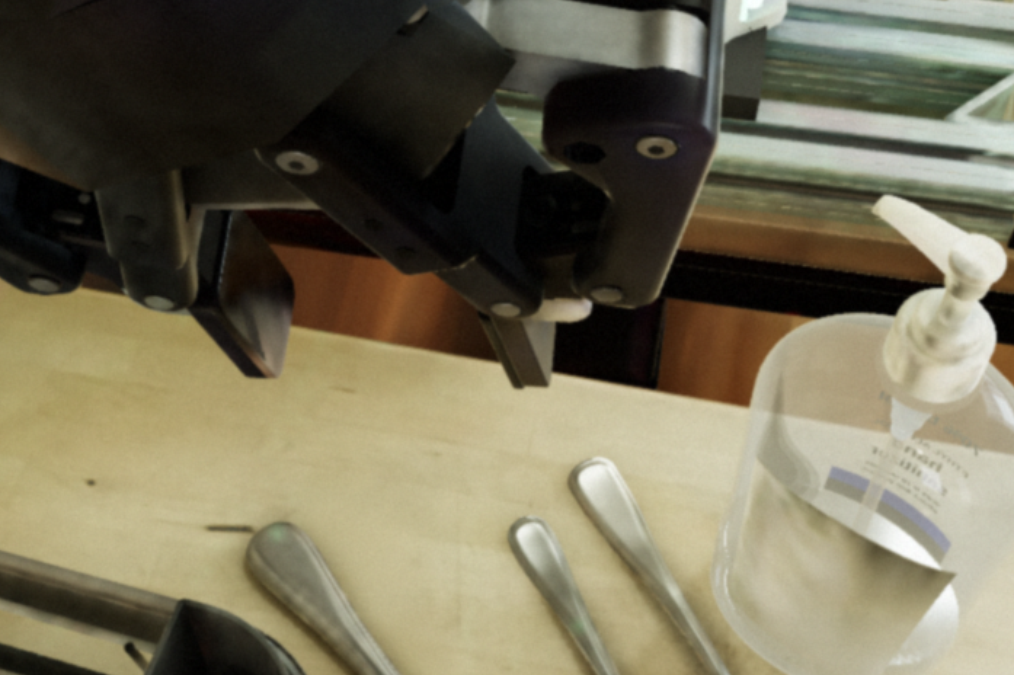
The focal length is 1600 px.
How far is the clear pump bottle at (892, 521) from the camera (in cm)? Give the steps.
True size ≈ 9.6 cm
Endpoints: (742, 448), (997, 572)
Size in pixels = sqrt((997 - 742)^2 + (572 - 448)^2) = 284 px
Distance from the camera = focal length * true size / size in pixels = 1600 * 9.6 / 284 = 54.1 cm
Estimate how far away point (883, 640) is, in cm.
59.1
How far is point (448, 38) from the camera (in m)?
0.201
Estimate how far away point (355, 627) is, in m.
0.662
